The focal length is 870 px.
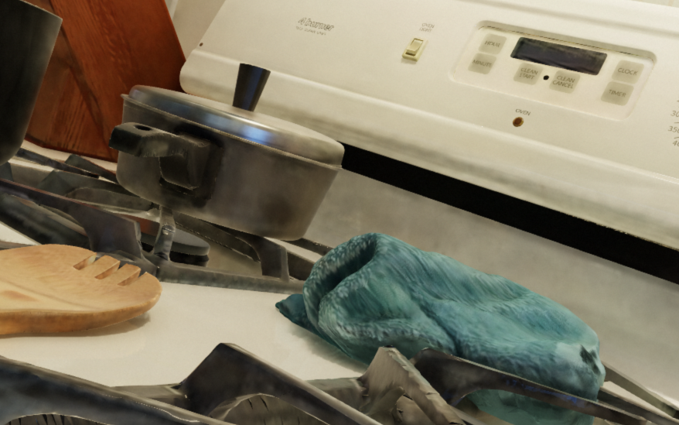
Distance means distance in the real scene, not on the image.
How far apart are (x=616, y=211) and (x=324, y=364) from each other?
0.254 metres

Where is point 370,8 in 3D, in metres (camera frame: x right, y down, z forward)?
(0.027, -0.174, 0.741)

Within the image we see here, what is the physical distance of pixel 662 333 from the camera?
579 millimetres

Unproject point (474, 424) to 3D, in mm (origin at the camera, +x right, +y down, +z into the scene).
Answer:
(55, 86, 353)

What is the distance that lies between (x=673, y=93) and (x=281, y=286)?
0.290 m

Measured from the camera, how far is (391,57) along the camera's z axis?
2.316 ft

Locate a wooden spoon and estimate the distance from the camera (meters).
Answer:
[32,273], 0.361 meters

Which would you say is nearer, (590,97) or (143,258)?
(143,258)

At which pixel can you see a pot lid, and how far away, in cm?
[271, 131], 54.5 cm

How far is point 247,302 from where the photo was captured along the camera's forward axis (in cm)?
48.7

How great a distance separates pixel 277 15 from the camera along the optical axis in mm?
791

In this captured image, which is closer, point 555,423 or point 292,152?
point 555,423

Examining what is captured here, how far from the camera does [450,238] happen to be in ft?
2.239

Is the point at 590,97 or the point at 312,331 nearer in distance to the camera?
the point at 312,331

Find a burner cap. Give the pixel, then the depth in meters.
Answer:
(182, 241), 0.609 meters

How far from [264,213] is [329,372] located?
0.615 feet

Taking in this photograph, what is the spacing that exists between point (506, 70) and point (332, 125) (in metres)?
0.146

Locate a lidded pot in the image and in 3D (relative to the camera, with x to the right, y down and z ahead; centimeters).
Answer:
(168, 178), at (-10.3, -2.0, 52.8)

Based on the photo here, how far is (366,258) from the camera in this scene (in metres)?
0.427

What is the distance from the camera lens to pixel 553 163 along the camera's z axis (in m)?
0.595

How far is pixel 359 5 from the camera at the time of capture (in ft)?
2.456
